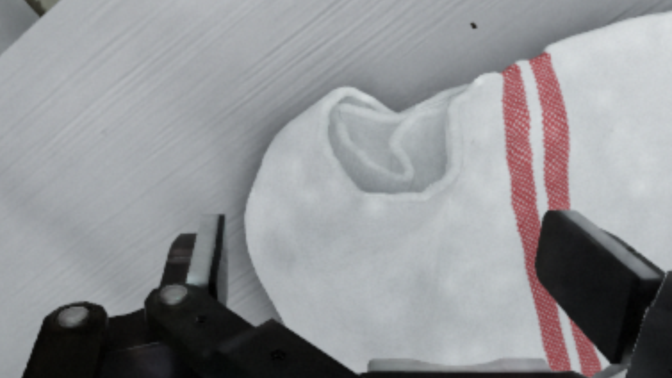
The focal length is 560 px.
Please identify which of pixel column 339, row 2 and pixel column 100, row 361 is nearest the camera. Tell me briefly.
=> Closer: pixel column 100, row 361
i need the depth for pixel column 467, row 368
Measure in cm. Tell me briefly.
=> Roughly 9.8 centimetres.
how far away is pixel column 441, row 122 from pixel column 100, row 361
Measure in cm. Tell me briefly.
=> About 14.4 centimetres.
Estimate the distance between the camera and pixel column 295, row 227. Measure in cm. Answer in a sentence.
=> It's roughly 18.3 centimetres from the lens.
Find the depth of pixel column 442, row 311. Measure in cm. Answer in a sentence.
=> It's about 21.2 centimetres away.
What's the z-distance of pixel column 532, row 220 from the camera (cm)? Tell me briefly.
=> 23.0 centimetres from the camera.
